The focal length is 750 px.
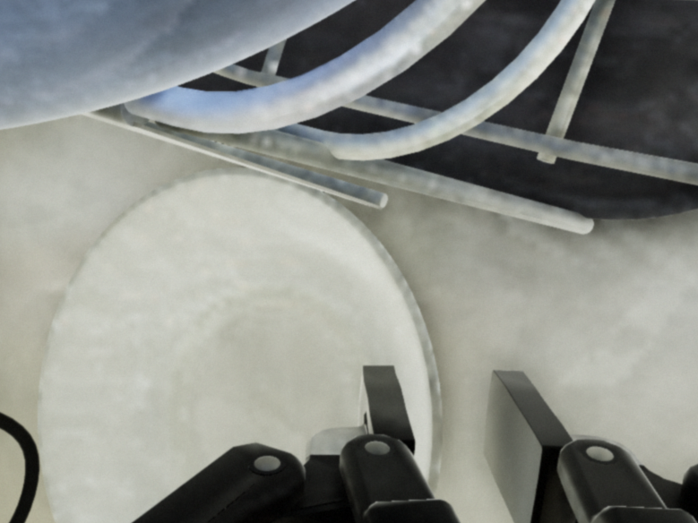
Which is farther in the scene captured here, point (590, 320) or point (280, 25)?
point (590, 320)

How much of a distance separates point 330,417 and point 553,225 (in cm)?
9.0

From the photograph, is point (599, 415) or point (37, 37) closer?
point (37, 37)

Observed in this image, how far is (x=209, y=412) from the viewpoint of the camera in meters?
0.235

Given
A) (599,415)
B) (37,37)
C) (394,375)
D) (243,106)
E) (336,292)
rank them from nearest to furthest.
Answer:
(37,37) < (243,106) < (394,375) < (599,415) < (336,292)

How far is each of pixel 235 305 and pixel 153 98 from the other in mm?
138

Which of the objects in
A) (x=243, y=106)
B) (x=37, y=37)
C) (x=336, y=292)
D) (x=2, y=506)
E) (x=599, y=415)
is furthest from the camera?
(x=2, y=506)

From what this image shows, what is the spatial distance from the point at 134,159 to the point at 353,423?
130mm

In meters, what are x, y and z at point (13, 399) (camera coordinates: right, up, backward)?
(-0.135, -0.056, -0.290)

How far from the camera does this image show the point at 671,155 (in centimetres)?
16.0

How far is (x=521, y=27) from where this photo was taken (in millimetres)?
183

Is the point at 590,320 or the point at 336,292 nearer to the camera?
the point at 590,320

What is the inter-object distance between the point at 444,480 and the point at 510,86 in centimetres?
12.1

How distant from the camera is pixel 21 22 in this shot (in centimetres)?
6.3

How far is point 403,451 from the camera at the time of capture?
120 mm

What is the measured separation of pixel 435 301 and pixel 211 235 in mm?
71

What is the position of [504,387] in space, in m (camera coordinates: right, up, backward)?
(0.032, -0.026, -0.157)

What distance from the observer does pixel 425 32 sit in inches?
3.30

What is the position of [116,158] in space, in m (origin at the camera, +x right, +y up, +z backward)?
(-0.087, 0.038, -0.276)

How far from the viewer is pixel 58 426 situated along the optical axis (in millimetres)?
231

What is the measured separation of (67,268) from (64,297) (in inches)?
2.20

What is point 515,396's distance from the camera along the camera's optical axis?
0.151 m

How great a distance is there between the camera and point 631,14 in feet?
0.562
